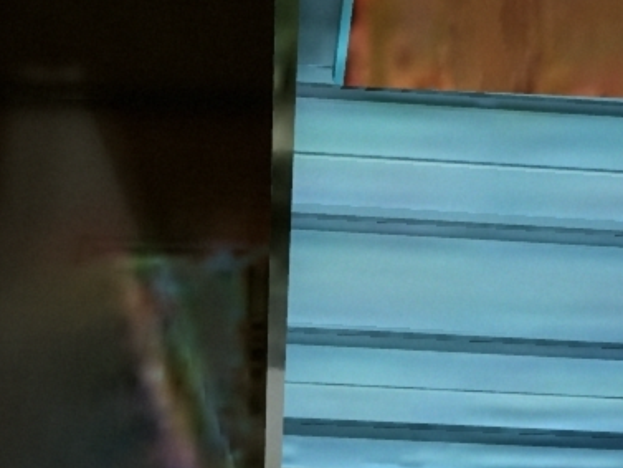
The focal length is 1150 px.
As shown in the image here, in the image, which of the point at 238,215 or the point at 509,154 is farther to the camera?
the point at 509,154

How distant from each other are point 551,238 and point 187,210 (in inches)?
4.62

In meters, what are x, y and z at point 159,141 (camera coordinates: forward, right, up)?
(0.269, -0.035, 0.022)

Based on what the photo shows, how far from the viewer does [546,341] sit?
0.358m

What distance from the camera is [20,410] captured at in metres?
0.208

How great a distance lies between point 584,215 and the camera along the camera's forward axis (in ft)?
1.024

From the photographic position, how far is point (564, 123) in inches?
11.46

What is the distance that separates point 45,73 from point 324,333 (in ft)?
0.408

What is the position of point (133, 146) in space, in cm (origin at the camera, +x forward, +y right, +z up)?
(26.7, -4.1, 2.0)

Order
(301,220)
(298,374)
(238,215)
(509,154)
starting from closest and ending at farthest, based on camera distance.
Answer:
1. (238,215)
2. (509,154)
3. (301,220)
4. (298,374)

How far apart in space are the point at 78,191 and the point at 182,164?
0.96 inches

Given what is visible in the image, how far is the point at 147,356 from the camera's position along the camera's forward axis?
0.719 ft

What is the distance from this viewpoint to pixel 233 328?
226mm

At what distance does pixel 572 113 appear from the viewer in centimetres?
29.0

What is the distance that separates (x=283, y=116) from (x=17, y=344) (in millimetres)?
107

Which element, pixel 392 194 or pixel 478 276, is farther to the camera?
pixel 478 276

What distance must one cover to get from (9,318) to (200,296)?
0.038 metres

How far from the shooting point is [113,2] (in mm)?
262

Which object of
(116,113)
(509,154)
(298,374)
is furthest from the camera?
(298,374)

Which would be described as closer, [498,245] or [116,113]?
[116,113]

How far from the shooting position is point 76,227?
0.805ft

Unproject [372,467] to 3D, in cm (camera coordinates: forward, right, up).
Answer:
(38.6, 2.0, -7.8)

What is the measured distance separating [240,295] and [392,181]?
0.083 meters
